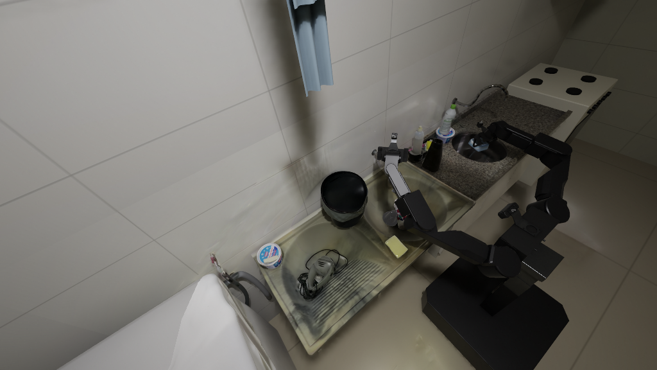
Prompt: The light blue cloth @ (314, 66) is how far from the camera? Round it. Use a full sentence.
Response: As far as I can tell, the light blue cloth @ (314, 66) is 0.5 metres from the camera.

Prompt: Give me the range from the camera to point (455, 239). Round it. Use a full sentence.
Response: The depth of point (455, 239) is 1.0 metres.

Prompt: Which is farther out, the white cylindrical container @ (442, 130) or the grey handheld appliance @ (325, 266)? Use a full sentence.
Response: As for the white cylindrical container @ (442, 130) and the grey handheld appliance @ (325, 266), the farther away is the white cylindrical container.

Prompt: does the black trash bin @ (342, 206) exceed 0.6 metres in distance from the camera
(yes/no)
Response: Yes.

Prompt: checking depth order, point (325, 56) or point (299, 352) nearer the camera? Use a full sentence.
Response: Comparing how far point (325, 56) and point (299, 352) are from the camera, the nearer is point (325, 56).

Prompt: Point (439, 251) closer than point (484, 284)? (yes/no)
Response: No.

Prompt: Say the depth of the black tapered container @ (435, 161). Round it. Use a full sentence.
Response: The depth of the black tapered container @ (435, 161) is 1.5 metres.

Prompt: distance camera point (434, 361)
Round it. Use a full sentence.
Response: Measured from the camera, point (434, 361) is 1.5 metres away.

